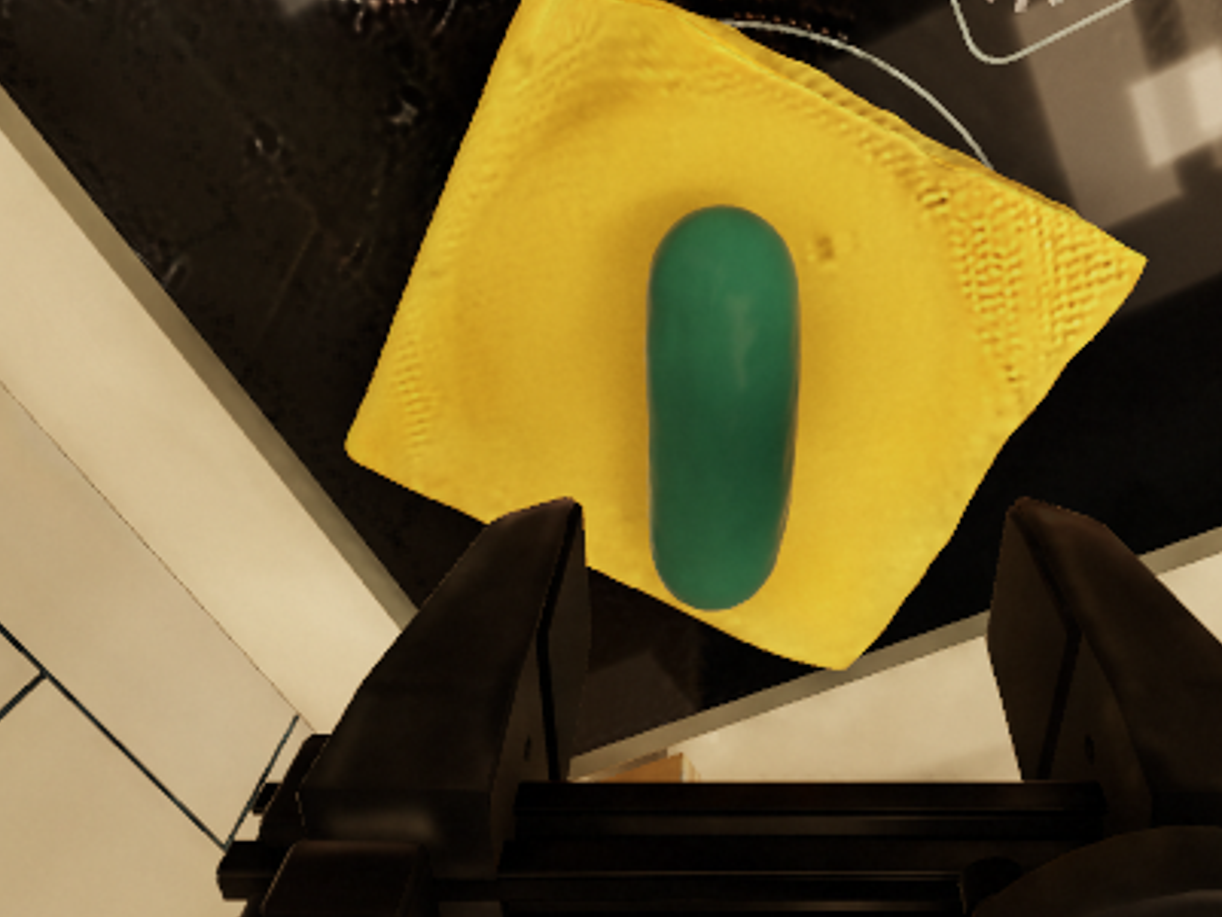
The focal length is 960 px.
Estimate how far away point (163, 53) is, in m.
0.15
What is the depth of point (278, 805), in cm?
8.3
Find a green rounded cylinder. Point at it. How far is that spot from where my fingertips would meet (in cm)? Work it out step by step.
Where the fingertips would meet: at (785, 569), depth ≈ 12.8 cm
Green rounded cylinder: at (726, 388), depth ≈ 14.1 cm
Ahead = object depth − fingertip depth = 14.1 − 12.8 = 1.3 cm
Right of the fingertips ≈ -0.8 cm
Down from the fingertips ≈ -2.4 cm
Total distance = √(ahead² + right² + down²) = √(1.3² + (-0.8)² + (-2.4)²) = 2.8 cm
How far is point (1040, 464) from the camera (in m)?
0.18
